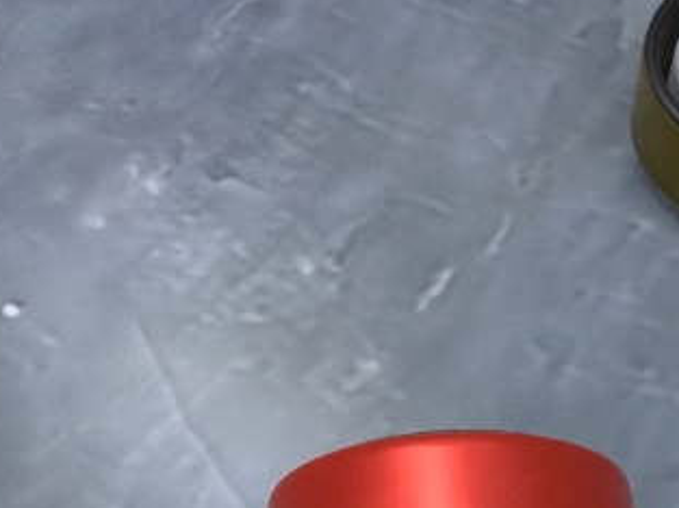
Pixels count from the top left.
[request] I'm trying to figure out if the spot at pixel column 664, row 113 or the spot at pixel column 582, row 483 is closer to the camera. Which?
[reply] The spot at pixel column 582, row 483
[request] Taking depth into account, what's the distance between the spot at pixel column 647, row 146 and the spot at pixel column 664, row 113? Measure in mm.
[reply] ~16 mm
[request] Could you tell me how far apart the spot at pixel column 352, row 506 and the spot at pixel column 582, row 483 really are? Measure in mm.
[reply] ~37 mm
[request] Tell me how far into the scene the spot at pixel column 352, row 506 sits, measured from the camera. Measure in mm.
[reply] ~164 mm
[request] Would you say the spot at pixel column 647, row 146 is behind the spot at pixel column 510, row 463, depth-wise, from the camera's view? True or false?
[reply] True
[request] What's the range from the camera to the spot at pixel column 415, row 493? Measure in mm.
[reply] ~160 mm
